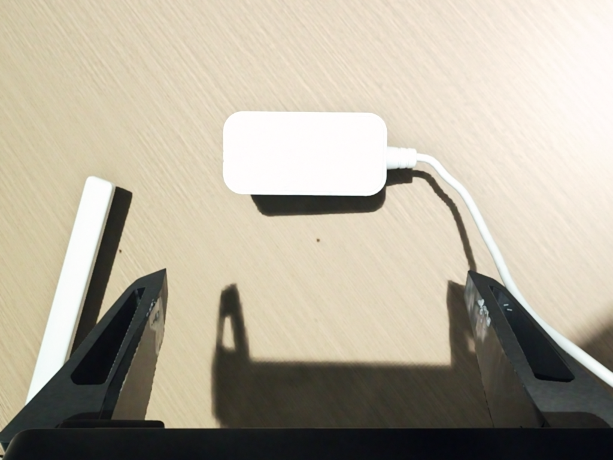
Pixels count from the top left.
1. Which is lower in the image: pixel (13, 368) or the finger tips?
Pixel (13, 368)
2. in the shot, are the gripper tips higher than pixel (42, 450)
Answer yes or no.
Yes
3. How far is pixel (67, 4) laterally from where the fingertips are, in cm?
Left 11.9 cm
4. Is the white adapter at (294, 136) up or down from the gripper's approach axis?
Up
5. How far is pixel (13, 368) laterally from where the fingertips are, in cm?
Left 15.8 cm
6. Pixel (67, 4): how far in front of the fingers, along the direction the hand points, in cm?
16.7 cm
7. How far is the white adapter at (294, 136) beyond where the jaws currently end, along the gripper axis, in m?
0.049 m
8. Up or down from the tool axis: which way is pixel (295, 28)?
Up
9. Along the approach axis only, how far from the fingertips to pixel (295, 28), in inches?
4.7 in
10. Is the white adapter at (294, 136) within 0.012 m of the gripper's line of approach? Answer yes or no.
No
